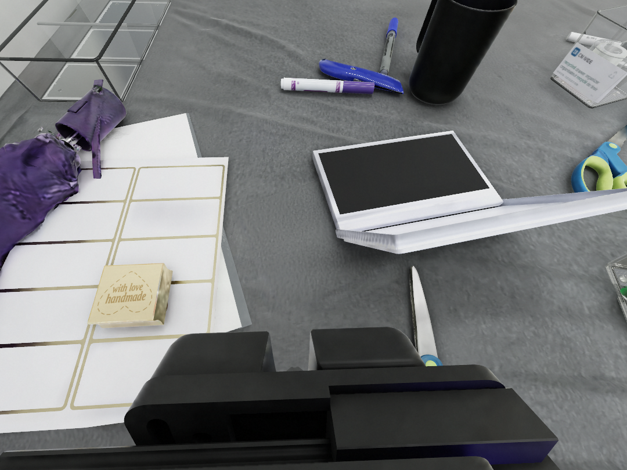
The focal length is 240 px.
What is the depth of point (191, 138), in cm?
31.8
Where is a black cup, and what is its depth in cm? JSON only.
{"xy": [453, 10], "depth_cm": 27.0}
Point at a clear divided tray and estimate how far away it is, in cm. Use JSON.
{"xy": [59, 54], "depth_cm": 37.5}
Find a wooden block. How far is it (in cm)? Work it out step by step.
Pixel: (126, 294)
Endpoints: (128, 264), (131, 326)
Span in the image = √((131 - 128)² + (326 - 264)²) = 62 px
Actual span ≈ 5.3 cm
Distance from the camera = focal length × actual span / span in the image = 240 × 5.3 / 62 = 20.5 cm
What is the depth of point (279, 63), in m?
0.399
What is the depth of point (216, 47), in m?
0.415
